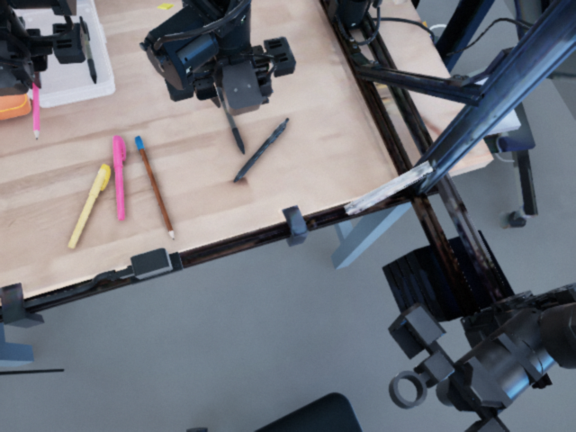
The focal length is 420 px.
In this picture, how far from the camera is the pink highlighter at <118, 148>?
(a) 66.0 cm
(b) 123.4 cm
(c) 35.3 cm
(a) 66.0 cm
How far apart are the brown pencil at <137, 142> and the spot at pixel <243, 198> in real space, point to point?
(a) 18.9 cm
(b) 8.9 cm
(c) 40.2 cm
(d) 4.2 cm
(a) 18.9 cm
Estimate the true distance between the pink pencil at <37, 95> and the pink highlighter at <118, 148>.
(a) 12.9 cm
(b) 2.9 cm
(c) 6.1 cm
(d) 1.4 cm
(a) 12.9 cm
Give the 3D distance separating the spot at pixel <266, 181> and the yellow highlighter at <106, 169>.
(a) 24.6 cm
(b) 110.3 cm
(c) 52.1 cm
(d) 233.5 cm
(a) 24.6 cm
